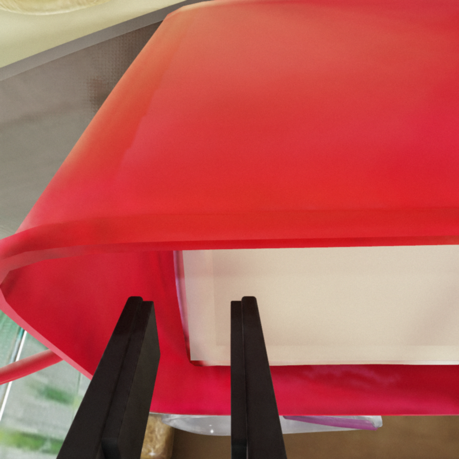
[request] how far do I still have to push forward to be even with the purple utensil @ column 361, row 423
(in centimetres)
[reply] 19.5 cm.
[request] Check whether the red pastry brush sits less than 7.3 cm away from the jaw tips. Write 1 for yes and 0 for no.
[reply] 0
[request] How far to the side of the end effector does the purple utensil @ column 361, row 423 lie in centimetres?
[reply] 16.9 cm to the right.
[request] In the left-right direction, how far is pixel column 11, row 372 from the fingers in centimetres?
[reply] 8.4 cm to the left.
[request] Determine if pixel column 16, row 13 is positioned left of the end effector. Write 1 for yes and 0 for no.
[reply] 1
[request] How far to go forward till I'm level with pixel column 16, row 13 in centimetres?
[reply] 8.0 cm.
[request] Where is the purple utensil @ column 361, row 423 vertically relative to where my hand is pointing, in the wrist camera image in centimetres?
[reply] 35.0 cm down.
[request] If the end effector should aim straight at pixel column 216, row 406, what in-plane move is needed in centimetres?
[reply] 0.5 cm to the right, 4.9 cm down.
